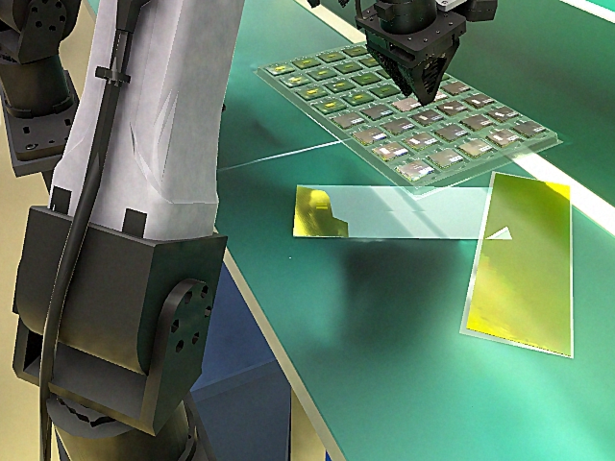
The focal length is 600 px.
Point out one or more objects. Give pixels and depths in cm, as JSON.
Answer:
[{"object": "clear plastic module tray", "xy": [504, 154], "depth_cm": 60.8}]

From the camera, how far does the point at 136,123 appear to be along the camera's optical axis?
25.2cm

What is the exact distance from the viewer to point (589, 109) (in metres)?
0.712

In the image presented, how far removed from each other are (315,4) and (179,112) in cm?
53.4

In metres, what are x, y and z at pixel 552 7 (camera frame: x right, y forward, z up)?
(0.416, 1.000, 0.381)

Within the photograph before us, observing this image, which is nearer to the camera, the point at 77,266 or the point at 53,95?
the point at 77,266

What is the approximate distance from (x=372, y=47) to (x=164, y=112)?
1.352 ft

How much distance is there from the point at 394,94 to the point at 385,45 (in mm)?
129

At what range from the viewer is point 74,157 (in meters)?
0.262

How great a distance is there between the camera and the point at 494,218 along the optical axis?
535 mm

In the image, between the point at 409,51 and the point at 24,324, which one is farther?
the point at 409,51

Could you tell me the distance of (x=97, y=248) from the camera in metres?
0.255

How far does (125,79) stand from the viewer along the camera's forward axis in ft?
0.808

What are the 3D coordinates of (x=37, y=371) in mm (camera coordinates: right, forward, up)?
(-130, 293, -68)

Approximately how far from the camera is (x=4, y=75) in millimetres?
617

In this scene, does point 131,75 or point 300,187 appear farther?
point 300,187

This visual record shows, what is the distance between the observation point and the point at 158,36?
0.809 ft

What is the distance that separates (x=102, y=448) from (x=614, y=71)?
31.21 inches
